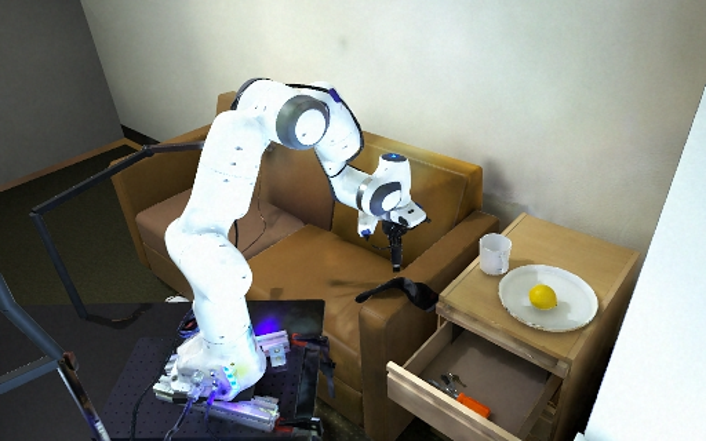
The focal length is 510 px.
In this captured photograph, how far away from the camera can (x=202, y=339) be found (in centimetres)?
111.0

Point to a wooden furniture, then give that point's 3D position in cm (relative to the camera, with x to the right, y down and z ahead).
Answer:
(550, 365), at (50.6, 37.2, 129.5)

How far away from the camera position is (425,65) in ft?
6.647

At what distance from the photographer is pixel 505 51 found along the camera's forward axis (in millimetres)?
1782

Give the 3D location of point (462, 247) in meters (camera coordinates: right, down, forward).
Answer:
(0.375, 0.092, 1.734)

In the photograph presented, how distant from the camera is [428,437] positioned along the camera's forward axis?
1.893m

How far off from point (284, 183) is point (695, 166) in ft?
6.240

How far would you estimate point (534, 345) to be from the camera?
1325 mm

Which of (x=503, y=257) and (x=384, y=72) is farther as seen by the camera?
(x=384, y=72)

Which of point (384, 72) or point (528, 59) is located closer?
point (528, 59)

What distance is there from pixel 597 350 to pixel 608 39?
96.0 cm

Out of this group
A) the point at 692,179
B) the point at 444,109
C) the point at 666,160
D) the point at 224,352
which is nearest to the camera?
the point at 692,179

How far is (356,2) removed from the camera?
2107mm

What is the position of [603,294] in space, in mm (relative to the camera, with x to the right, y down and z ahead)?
(715, 211, 1449)

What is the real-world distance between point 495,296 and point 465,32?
98.5cm

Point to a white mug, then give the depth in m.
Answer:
(494, 247), 1.571 m

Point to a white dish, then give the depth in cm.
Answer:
(578, 313), 138.4 cm

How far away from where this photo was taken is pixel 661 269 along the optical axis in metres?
0.775

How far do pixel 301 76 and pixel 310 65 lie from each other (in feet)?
0.338

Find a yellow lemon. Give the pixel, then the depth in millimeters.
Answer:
(538,296), 1372 millimeters

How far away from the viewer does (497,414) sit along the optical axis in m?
1.345

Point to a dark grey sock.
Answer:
[424,295]
